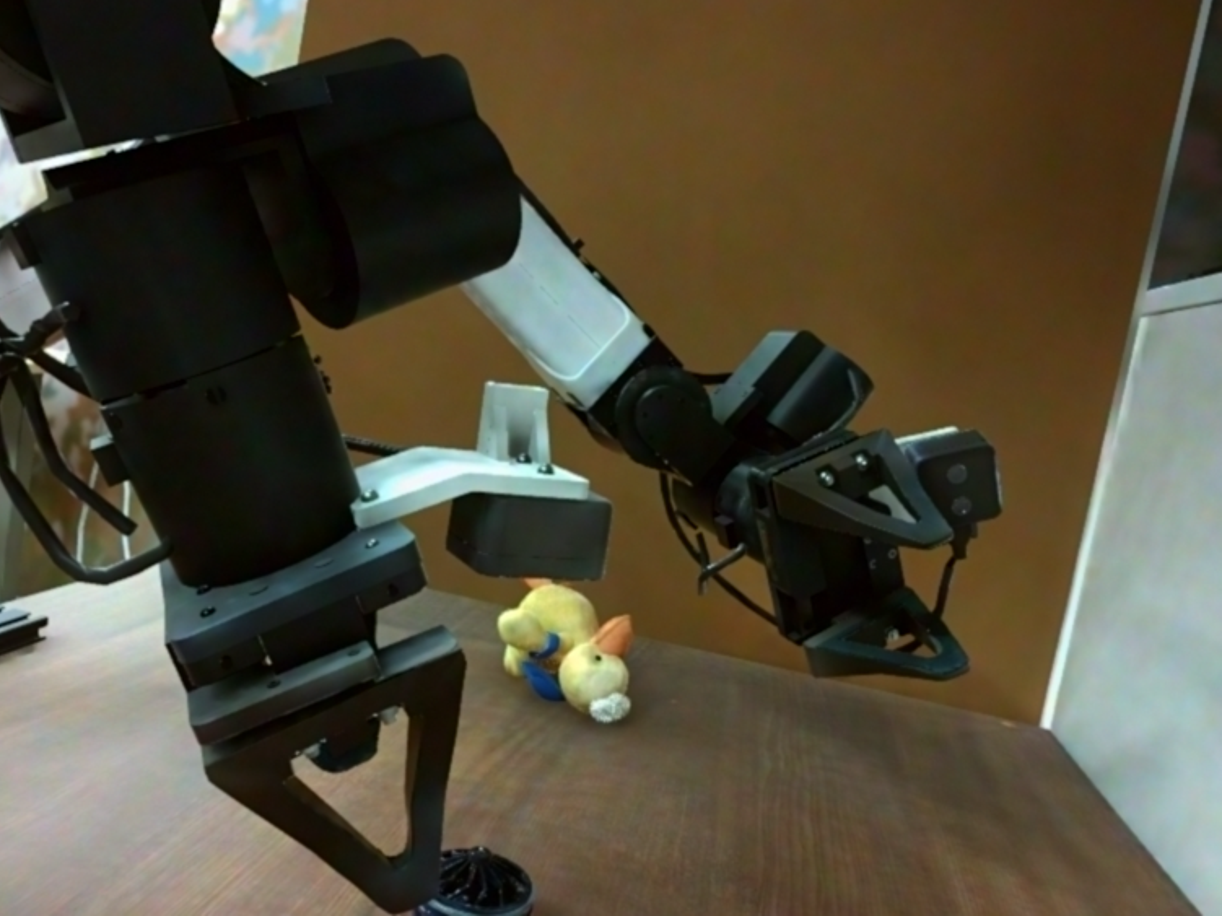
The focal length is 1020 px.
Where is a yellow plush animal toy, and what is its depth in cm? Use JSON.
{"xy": [589, 666], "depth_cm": 70.9}
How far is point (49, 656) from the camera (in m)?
0.656
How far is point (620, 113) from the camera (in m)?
0.775
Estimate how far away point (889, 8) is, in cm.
77.5
